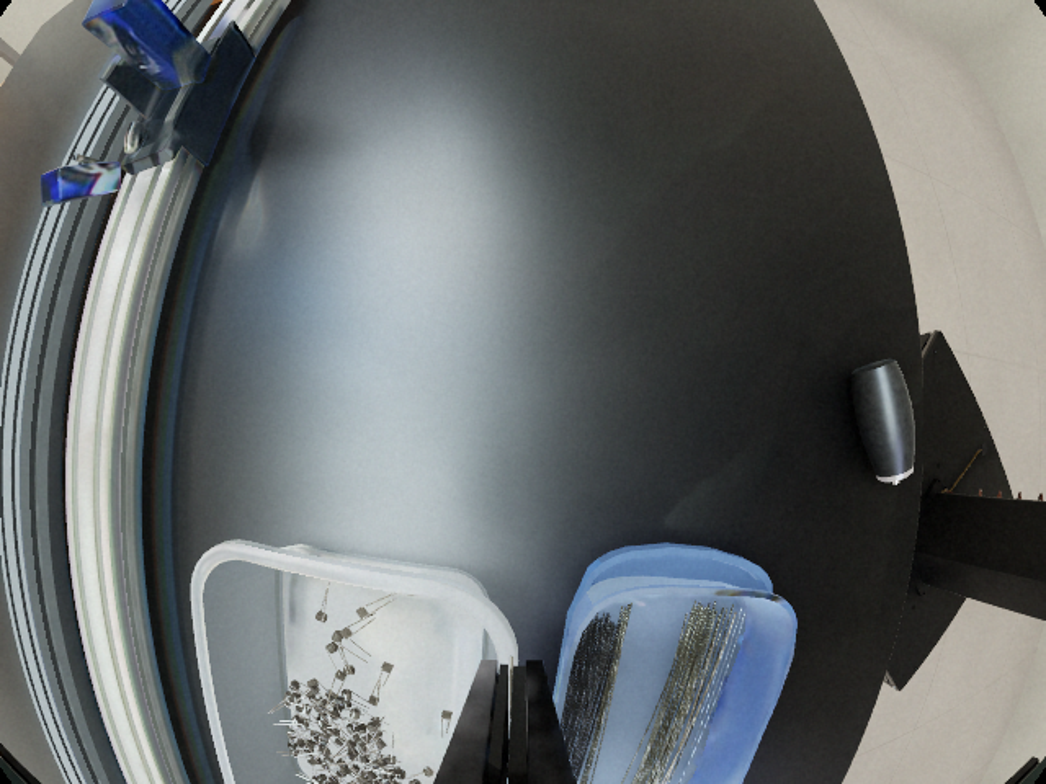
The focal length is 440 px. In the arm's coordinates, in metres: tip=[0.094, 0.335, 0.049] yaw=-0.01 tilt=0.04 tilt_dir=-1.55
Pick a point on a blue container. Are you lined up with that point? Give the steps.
Blue container: at (713, 761)
Spot straight below the gripper: (513, 678)
Offset right in the picture ≈ 0.083 m
Offset up in the picture ≈ -0.074 m
Picture right, in the arm's axes = (cos(yaw), sin(yaw)) = (cos(-0.01), sin(-0.01)) = (1.000, -0.010)
Picture up, in the arm's axes = (-sin(yaw), cos(yaw)) = (0.010, 1.000)
Move = offset right × picture right + offset up × picture up = 0.083 × (1.000, -0.010) + (-0.074) × (0.010, 1.000) = (0.082, -0.075) m
Target = tip + move = (0.094, 0.335) + (0.082, -0.075) = (0.176, 0.260) m
Length of the move = √(0.082² + (-0.075)²) = 0.111 m
Lined up (within 0.02 m)? 0.111 ≥ 0.02, so no
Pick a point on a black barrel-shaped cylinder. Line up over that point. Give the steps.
Black barrel-shaped cylinder: at (893, 453)
Spot straight below the gripper: (513, 678)
Offset right in the picture ≈ 0.152 m
Offset up in the picture ≈ 0.056 m
Picture right, in the arm's axes = (cos(yaw), sin(yaw)) = (cos(-0.01), sin(-0.01)) = (1.000, -0.010)
Picture up, in the arm's axes = (-sin(yaw), cos(yaw)) = (0.010, 1.000)
Move = offset right × picture right + offset up × picture up = 0.152 × (1.000, -0.010) + 0.056 × (0.010, 1.000) = (0.153, 0.054) m
Target = tip + move = (0.094, 0.335) + (0.153, 0.054) = (0.247, 0.389) m
Length of the move = √(0.153² + 0.054²) = 0.162 m
Lined up already (within 0.02 m)? 0.162 ≥ 0.02, so no
